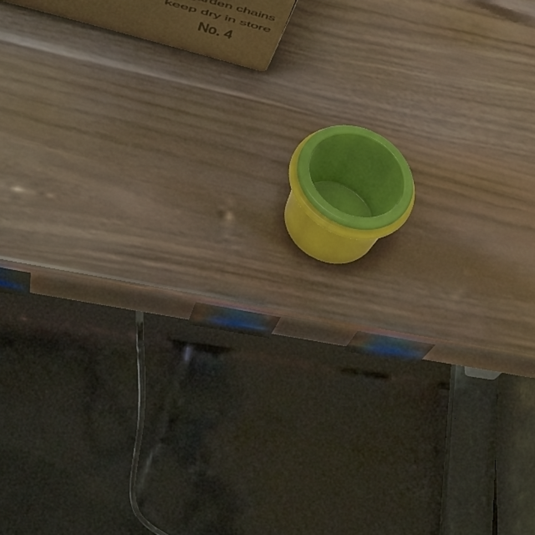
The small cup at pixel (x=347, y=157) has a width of 50 mm.
